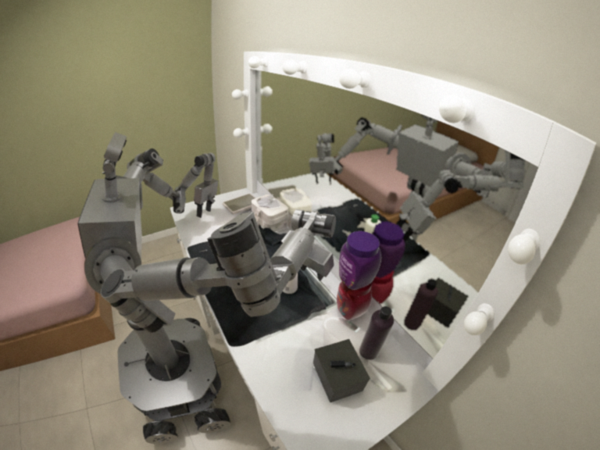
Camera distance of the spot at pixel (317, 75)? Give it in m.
around 0.899 m

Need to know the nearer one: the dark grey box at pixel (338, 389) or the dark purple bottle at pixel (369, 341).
the dark grey box

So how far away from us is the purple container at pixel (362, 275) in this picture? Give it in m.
around 0.875 m

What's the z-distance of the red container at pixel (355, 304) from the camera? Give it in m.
around 0.946 m

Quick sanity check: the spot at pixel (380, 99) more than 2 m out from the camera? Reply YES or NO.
NO

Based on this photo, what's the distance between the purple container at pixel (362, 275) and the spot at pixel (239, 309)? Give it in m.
around 0.477 m

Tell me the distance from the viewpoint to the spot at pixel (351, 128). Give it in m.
around 0.869 m

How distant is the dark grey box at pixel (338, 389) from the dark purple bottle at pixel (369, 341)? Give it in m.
around 0.188 m

